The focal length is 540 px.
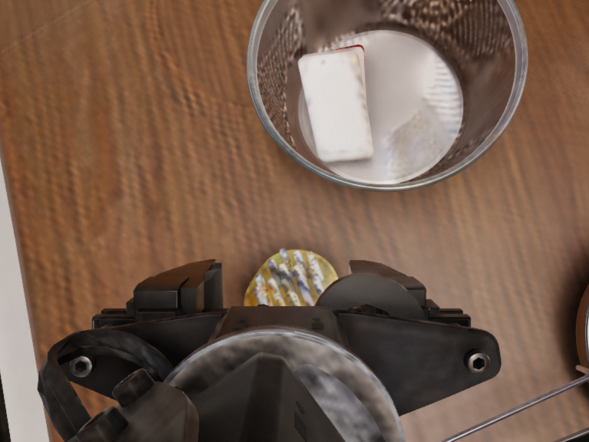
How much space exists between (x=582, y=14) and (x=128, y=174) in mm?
242

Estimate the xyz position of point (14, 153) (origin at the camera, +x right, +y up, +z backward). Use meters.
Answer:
(-0.151, 0.036, -0.293)

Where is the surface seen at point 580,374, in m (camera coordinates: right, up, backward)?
(0.127, -0.068, -0.240)

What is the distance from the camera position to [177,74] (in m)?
0.29

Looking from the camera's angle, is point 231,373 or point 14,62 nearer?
point 231,373

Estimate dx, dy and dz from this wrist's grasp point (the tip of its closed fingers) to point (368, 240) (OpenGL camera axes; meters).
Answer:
(0.039, 0.016, -0.071)

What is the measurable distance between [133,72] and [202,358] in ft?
0.81

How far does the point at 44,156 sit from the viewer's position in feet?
0.95

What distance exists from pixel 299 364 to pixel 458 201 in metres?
0.20

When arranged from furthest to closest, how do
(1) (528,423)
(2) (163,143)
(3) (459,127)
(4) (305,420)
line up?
(2) (163,143)
(3) (459,127)
(1) (528,423)
(4) (305,420)

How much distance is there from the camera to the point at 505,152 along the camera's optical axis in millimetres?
261

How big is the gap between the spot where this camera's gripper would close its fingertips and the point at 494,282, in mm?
113

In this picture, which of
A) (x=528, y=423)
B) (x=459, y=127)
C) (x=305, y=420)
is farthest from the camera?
(x=459, y=127)

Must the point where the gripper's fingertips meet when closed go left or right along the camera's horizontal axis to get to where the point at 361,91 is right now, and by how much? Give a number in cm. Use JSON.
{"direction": "right", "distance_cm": 3.4}

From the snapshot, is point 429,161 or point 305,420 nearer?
point 305,420

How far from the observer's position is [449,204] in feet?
0.85

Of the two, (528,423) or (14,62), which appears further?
(14,62)

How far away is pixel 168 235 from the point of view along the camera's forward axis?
0.28m

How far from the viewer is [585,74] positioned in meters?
0.26

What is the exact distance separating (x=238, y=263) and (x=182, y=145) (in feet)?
0.23

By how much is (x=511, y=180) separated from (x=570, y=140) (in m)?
0.03

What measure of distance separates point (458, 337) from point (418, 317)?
0.01 m

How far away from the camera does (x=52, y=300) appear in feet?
0.91

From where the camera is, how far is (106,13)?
30.1 cm

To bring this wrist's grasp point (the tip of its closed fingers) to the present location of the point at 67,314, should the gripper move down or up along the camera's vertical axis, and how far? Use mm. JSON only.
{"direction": "down", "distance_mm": 22}

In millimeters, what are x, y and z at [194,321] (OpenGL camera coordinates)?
(-23, -23, -125)

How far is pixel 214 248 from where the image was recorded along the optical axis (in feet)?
0.89
